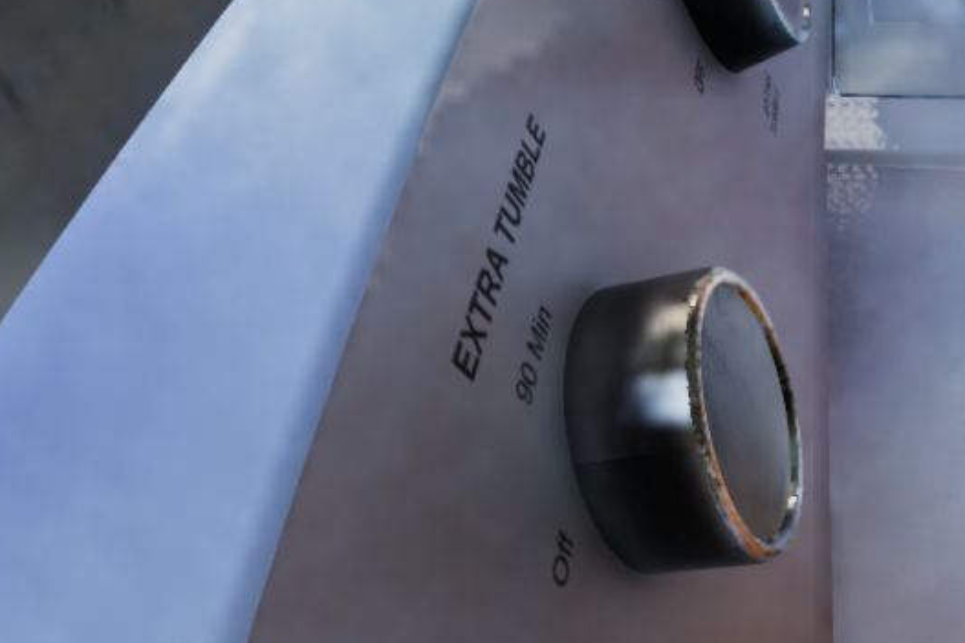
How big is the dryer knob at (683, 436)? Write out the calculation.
Physical span ~ 4.5 cm
Edges: (657, 276), (706, 569)
Apparent span = sqrt((706 - 657)**2 + (569 - 276)**2) = 297 px
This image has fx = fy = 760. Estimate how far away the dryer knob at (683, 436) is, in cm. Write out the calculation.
Depth = focal length * physical span / apparent span = 760 * 4.5 / 297 = 11.5 cm
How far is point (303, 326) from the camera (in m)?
0.08
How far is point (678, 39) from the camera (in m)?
0.19
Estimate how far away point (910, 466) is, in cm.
23.5
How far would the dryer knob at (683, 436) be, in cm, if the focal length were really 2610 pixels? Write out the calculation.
Depth = focal length * physical span / apparent span = 2610 * 4.5 / 297 = 39.5 cm
